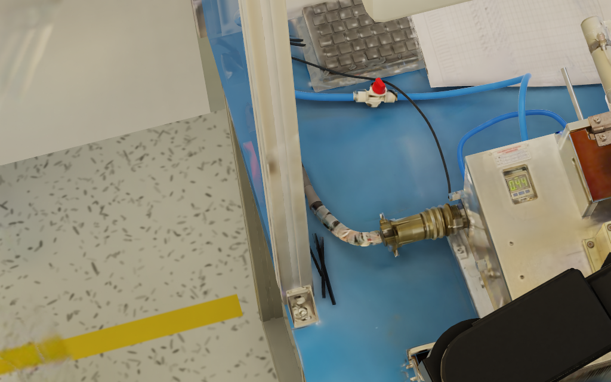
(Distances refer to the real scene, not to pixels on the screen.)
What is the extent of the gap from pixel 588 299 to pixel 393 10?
0.528m

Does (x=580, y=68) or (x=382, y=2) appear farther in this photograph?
(x=580, y=68)

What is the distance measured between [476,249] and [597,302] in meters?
0.494

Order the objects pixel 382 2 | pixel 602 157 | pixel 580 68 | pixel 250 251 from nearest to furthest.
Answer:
1. pixel 382 2
2. pixel 602 157
3. pixel 580 68
4. pixel 250 251

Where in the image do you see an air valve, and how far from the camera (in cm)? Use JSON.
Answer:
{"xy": [375, 92], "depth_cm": 214.0}

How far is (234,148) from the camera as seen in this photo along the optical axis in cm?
247.2

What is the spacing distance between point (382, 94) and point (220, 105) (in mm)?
1133

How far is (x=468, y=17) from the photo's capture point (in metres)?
2.215

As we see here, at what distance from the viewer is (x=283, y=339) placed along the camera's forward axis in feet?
9.555

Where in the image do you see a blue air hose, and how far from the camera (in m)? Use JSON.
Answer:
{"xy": [425, 96], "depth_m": 2.151}

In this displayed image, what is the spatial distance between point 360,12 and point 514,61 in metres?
0.228

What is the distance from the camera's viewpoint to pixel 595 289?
59.69 inches

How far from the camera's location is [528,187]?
189.4cm

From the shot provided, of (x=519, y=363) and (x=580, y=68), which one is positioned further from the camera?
(x=580, y=68)

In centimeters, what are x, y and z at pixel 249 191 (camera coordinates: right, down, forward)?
(-9.0, 0.1, 256.8)

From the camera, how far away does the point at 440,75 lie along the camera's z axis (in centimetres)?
216.5

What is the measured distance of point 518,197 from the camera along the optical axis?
74.41 inches

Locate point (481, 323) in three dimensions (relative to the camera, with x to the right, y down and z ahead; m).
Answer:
(0.164, 0.124, 1.488)

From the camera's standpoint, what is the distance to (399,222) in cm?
198.1
